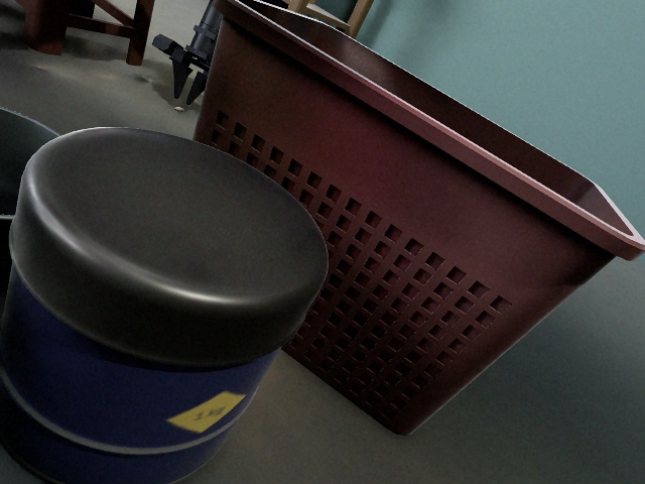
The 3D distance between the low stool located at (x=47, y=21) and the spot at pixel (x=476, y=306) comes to 913 mm.
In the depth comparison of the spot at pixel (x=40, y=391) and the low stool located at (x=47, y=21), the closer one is the spot at pixel (x=40, y=391).
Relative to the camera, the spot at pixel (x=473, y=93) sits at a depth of 2248 mm.
